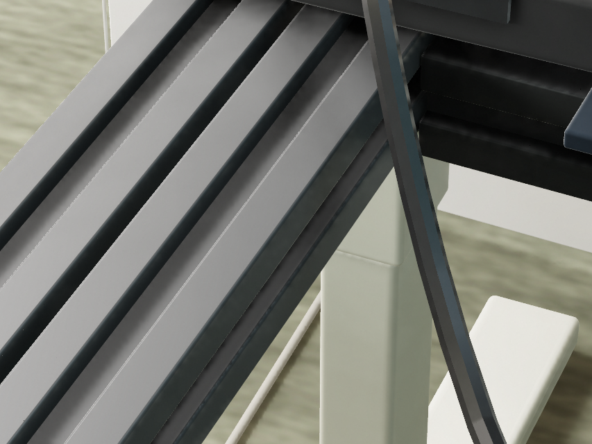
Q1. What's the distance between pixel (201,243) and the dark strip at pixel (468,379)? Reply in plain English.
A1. Pixel (201,243) and the dark strip at pixel (468,379) sit about 6.6 cm from each other.

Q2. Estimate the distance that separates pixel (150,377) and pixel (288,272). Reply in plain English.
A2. Between pixel (150,377) and pixel (288,272), the distance is 6.4 cm.

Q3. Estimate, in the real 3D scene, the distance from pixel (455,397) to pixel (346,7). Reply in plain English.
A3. The vector from pixel (455,397) to pixel (346,7) has a length of 103.9 cm.

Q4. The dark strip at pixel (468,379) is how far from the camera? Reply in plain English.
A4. The estimated depth of the dark strip at pixel (468,379) from the camera is 52.0 cm.

